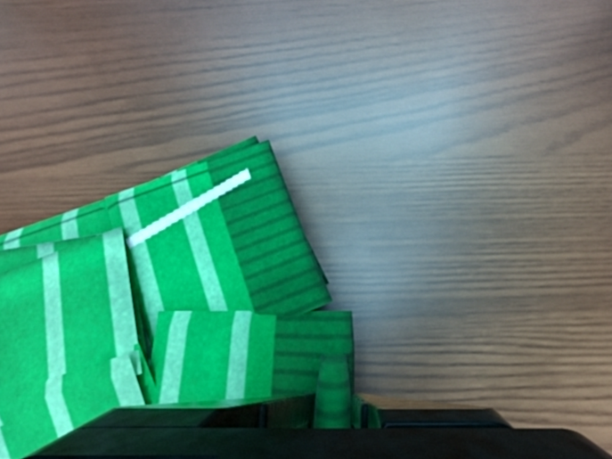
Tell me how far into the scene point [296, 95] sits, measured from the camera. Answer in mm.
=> 168 mm
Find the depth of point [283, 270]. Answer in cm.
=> 12.3 cm
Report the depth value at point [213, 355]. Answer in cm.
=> 11.9 cm
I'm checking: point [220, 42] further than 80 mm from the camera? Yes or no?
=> Yes
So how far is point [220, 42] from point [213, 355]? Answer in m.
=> 0.183 m
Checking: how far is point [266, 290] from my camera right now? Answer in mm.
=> 123 mm
